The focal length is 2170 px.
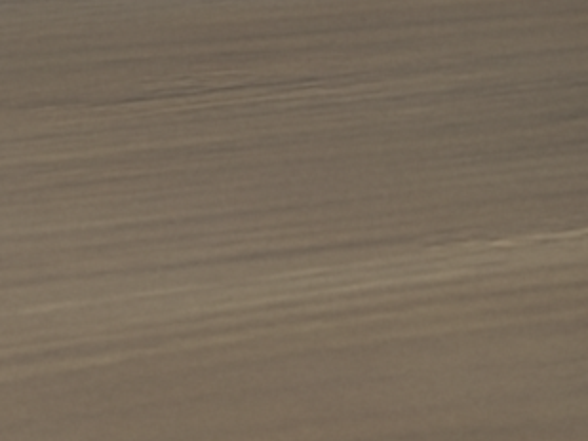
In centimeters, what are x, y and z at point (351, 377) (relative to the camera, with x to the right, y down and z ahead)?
(0.9, 2.6, 35.3)

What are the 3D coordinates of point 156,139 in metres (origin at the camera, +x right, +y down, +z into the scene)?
(-0.028, -0.016, 0.441)

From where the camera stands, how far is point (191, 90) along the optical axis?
46.6cm

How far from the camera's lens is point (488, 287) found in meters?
0.38

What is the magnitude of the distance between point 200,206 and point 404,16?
0.12m

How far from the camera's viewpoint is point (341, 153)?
0.44m

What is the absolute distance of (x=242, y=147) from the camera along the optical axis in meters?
0.44

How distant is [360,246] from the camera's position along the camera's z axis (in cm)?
39.8

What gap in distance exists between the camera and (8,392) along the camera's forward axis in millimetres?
345

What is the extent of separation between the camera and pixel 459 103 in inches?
18.21

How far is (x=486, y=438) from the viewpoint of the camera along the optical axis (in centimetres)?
33.6

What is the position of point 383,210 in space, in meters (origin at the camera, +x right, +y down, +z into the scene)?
(0.017, -0.002, 0.412)

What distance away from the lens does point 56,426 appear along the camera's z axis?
335 millimetres
